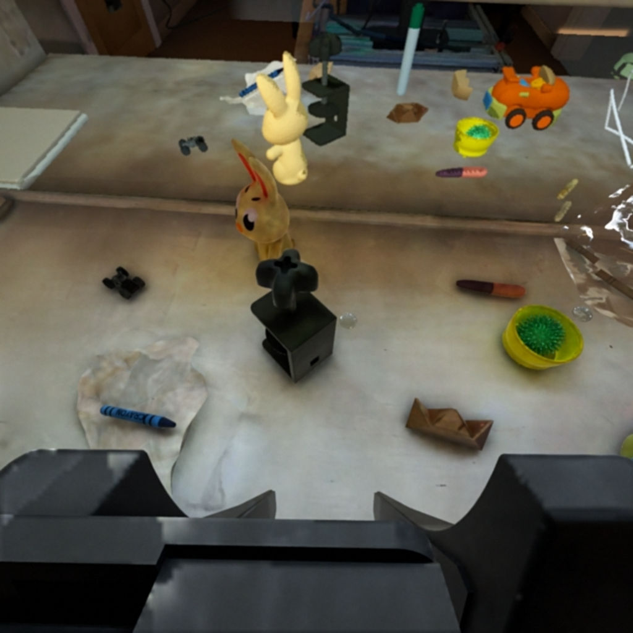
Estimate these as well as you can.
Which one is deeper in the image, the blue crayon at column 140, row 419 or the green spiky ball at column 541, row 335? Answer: the green spiky ball
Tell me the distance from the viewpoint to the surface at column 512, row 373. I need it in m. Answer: about 0.299 metres
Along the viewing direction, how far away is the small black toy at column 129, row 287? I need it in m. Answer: about 0.334 metres
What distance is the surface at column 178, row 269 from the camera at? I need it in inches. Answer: about 14.3 inches
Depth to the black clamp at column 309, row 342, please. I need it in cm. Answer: about 24.3 centimetres
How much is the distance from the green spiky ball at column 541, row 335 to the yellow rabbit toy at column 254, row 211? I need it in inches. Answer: about 11.1 inches
